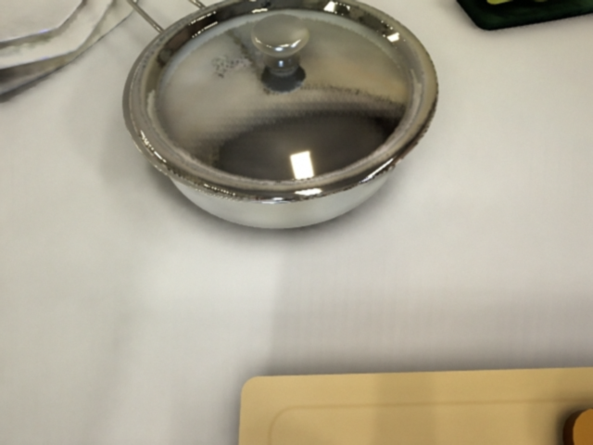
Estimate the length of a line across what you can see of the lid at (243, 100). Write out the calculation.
True span ≈ 9.3 cm
Endpoints: (129, 100), (438, 100)
Span in the image = 438 - 129 = 309 px
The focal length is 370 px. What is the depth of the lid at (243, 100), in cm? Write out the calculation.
Distance = focal length × true span / span in the image = 370 × 9.3 / 309 = 11.1 cm
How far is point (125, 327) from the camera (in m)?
0.106
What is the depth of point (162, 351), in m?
0.103
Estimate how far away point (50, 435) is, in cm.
9.3
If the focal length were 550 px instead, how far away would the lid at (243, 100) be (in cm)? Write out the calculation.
Distance = focal length × true span / span in the image = 550 × 9.3 / 309 = 16.6 cm
